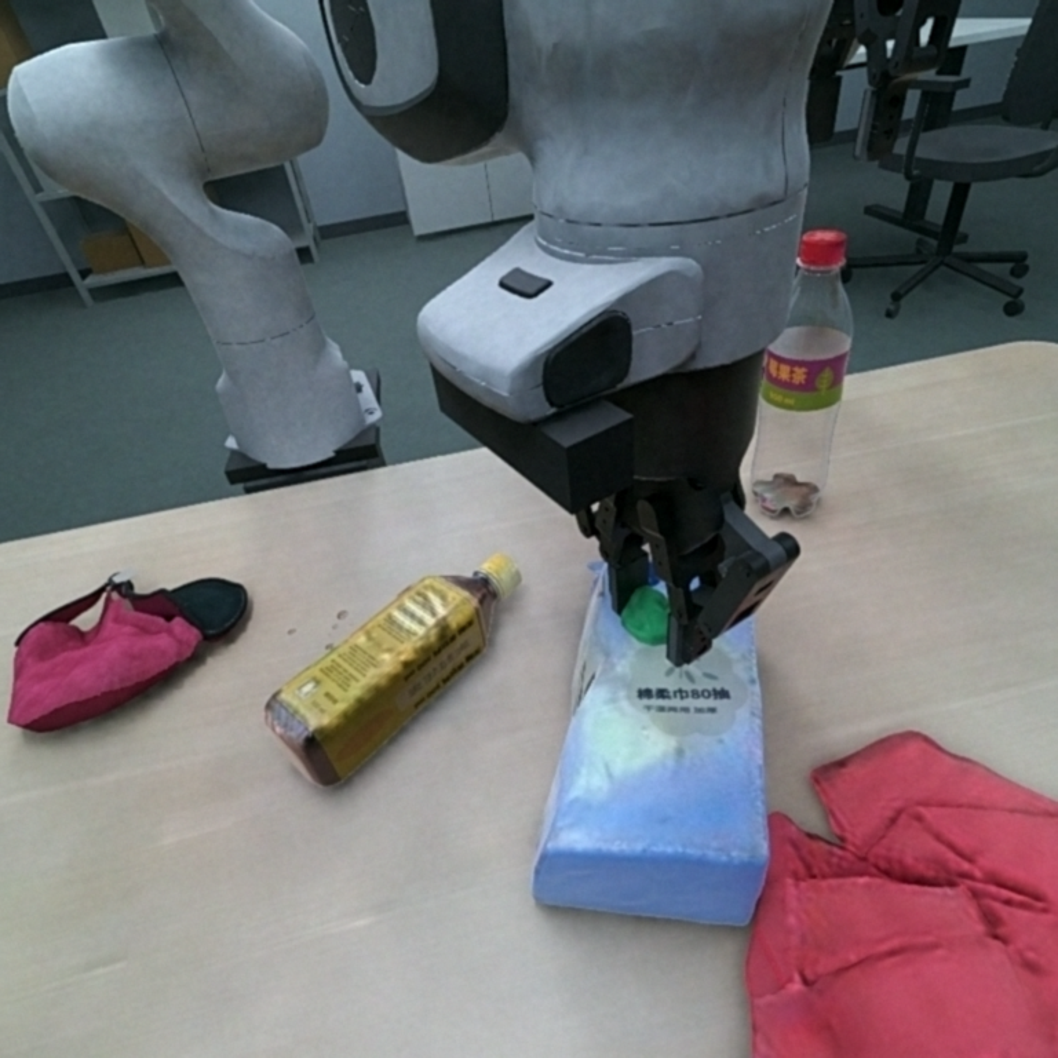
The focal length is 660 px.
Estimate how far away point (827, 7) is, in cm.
16.9
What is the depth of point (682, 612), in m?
0.301
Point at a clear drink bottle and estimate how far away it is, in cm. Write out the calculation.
Pixel: (809, 423)
Endpoints: (779, 510), (823, 266)
Span in the image = sqrt((823 - 779)^2 + (510 - 266)^2) = 248 px
Real span ≈ 20.4 cm
Distance = focal length * real span / span in the image = 660 * 20.4 / 248 = 54.3 cm
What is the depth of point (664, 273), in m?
0.187
